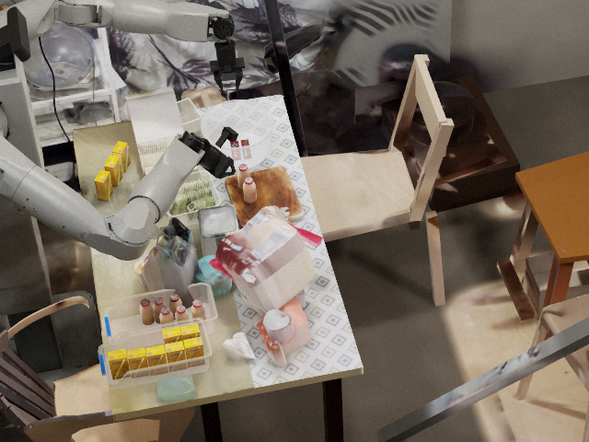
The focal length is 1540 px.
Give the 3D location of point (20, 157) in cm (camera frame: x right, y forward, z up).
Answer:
(-69.0, 388.6, 16.1)

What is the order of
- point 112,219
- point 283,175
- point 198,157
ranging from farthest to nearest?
point 283,175, point 198,157, point 112,219

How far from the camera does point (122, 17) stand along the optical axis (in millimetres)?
4465

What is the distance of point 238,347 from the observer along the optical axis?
4.149 meters

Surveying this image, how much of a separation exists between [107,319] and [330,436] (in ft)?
2.337

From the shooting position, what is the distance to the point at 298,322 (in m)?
4.159

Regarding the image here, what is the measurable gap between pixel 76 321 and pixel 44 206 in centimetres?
113.7

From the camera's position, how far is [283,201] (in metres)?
4.542

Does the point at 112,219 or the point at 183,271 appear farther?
the point at 183,271

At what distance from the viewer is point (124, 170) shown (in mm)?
4681

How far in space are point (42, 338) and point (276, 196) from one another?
33.06 inches

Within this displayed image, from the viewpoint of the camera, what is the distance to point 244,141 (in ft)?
15.599

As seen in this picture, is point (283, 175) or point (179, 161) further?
point (283, 175)

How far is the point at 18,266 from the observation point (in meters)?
4.398

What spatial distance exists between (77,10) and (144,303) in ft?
2.943

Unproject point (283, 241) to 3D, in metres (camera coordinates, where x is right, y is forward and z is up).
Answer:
(-0.029, 4.165, -0.056)

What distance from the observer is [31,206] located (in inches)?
151.91

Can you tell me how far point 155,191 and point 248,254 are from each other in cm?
33.7

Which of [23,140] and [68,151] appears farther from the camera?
[68,151]

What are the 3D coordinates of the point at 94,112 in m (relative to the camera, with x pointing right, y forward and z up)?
(-0.660, 5.081, 0.357)

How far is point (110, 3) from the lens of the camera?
4.475m

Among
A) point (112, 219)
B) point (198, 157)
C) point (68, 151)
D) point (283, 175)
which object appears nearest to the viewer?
point (112, 219)

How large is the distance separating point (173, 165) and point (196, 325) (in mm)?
435
